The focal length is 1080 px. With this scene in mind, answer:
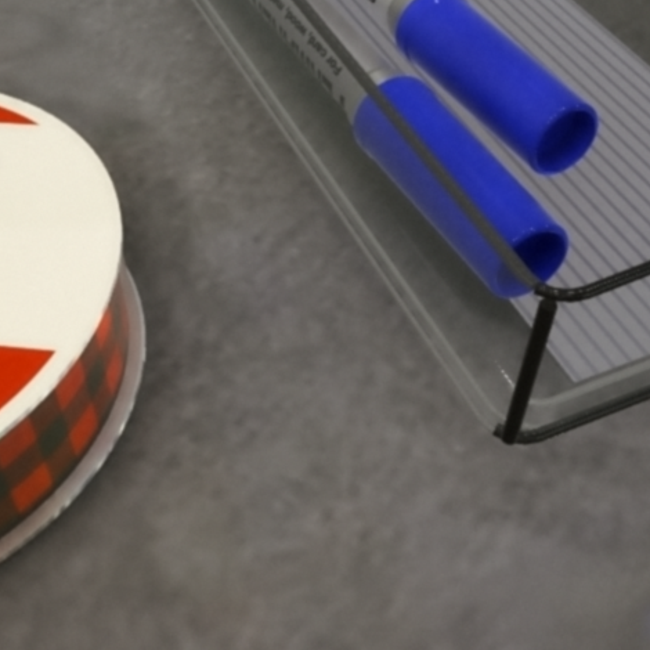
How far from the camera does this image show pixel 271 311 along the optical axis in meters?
0.20

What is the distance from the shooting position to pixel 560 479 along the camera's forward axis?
17.2 cm

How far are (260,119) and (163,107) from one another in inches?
0.93

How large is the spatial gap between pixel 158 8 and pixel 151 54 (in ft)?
0.06

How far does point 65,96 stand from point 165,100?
0.02m

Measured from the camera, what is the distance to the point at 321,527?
167 millimetres

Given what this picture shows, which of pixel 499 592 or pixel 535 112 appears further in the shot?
pixel 535 112

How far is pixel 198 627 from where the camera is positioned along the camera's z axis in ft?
0.51

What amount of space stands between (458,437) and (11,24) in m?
0.16

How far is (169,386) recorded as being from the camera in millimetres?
185

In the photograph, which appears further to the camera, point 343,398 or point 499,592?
point 343,398

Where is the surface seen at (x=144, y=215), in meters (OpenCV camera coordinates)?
(-0.036, -0.022, 0.215)

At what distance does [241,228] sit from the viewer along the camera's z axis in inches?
8.31

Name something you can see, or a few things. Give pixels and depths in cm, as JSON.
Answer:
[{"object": "silver marker", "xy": [472, 40], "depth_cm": 20.9}]

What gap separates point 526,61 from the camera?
0.20m

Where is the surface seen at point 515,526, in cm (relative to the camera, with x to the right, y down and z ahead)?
(2.9, 3.0, 16.7)

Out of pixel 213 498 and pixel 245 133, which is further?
pixel 245 133

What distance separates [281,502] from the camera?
6.67 inches
